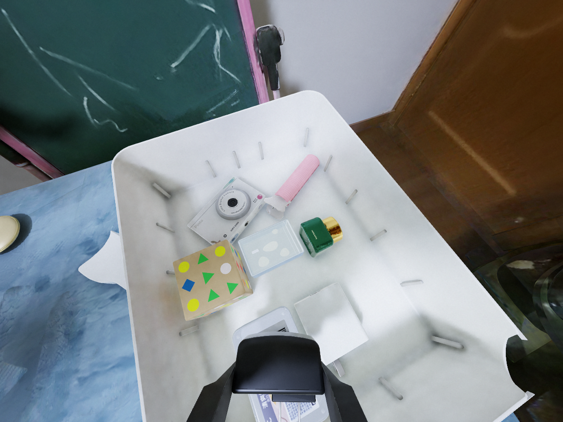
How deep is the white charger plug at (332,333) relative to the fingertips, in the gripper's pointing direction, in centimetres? 4.1 centimetres
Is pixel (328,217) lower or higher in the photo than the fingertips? higher
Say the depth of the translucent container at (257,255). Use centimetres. 21.5 centimetres
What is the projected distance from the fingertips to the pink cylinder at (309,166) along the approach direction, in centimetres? 10.6 centimetres
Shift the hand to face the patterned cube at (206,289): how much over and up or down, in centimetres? left 6.7 centimetres, then up 4.5 centimetres
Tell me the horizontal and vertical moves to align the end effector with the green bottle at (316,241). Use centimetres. right 4.1 centimetres, then up 8.7 centimetres
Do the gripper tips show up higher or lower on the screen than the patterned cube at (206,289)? lower
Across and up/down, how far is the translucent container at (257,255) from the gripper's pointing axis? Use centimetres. left 2.5 centimetres, then up 7.1 centimetres
